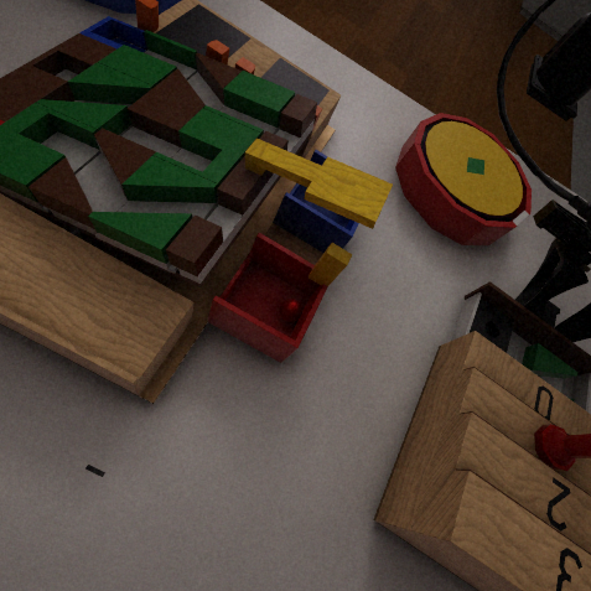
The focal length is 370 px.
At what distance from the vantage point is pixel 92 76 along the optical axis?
26.9cm

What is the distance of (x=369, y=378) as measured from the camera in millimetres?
299

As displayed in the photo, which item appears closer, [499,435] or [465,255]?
[499,435]

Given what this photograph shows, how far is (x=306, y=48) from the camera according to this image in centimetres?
44.2

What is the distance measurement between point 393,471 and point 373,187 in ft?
0.665

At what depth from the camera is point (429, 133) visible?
38.4cm

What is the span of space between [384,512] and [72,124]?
327 millimetres

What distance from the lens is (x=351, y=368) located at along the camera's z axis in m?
0.297

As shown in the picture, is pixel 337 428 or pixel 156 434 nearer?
pixel 156 434

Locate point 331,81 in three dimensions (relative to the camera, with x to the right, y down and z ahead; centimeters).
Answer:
(4.5, -25.5, 43.2)

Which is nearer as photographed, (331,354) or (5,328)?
(5,328)

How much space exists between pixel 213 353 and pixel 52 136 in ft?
0.594

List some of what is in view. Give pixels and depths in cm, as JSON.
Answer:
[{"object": "wooden stepped box", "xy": [491, 416], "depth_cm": 24.7}, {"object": "maze", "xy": [15, 254], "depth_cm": 22.0}, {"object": "yellow disc", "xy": [497, 183], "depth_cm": 38.6}]

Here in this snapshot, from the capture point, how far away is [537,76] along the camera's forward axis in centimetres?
48.6

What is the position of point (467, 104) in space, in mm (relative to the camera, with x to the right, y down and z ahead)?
(920, -1009, 1878)

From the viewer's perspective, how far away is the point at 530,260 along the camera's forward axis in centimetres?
41.4

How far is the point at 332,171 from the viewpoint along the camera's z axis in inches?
9.09

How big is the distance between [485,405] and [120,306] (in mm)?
244
